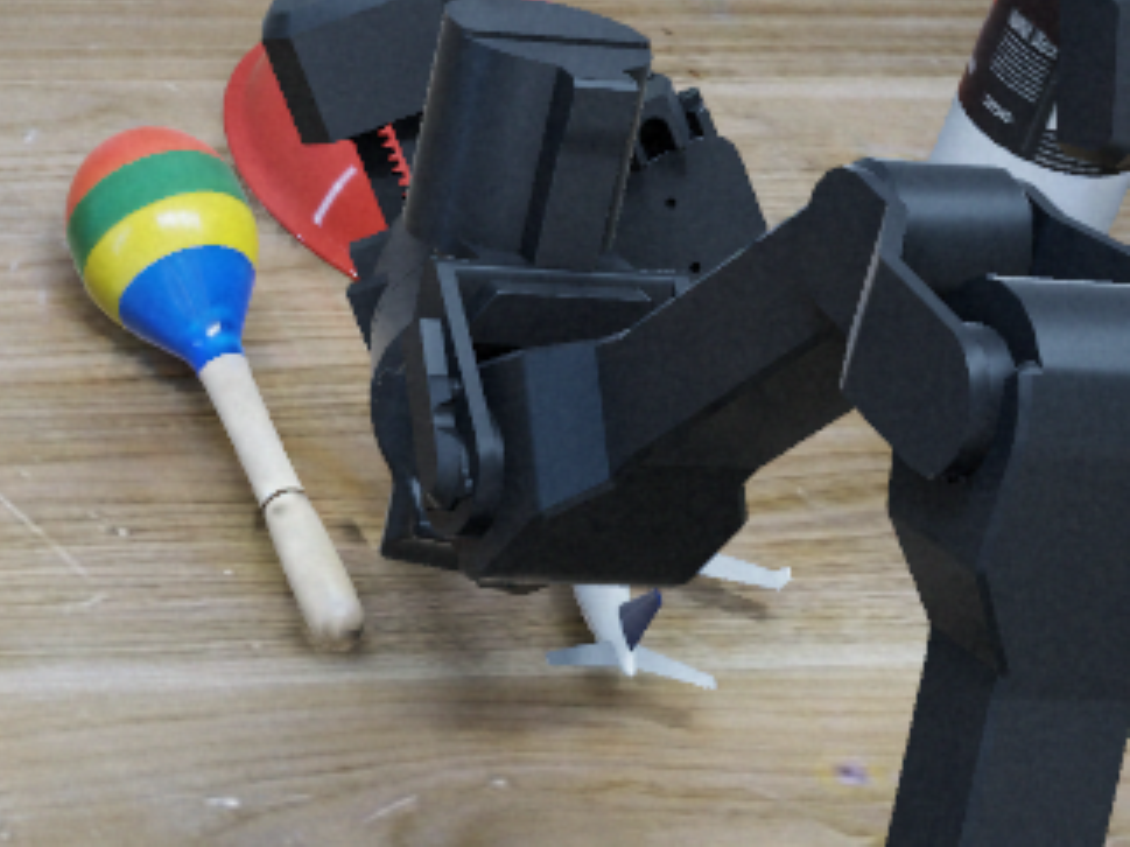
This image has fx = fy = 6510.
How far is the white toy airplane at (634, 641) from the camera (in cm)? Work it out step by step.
Real span ≈ 2.4 cm
Edges: (630, 674), (642, 595)
Span in pixels = √((642 − 630)² + (674 − 595)²) = 80 px
Distance = focal length × real span / span in pixels = 6510 × 2.4 / 80 = 195.3 cm
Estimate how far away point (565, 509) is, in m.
1.659
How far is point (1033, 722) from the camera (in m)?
1.480
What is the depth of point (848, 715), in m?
1.979
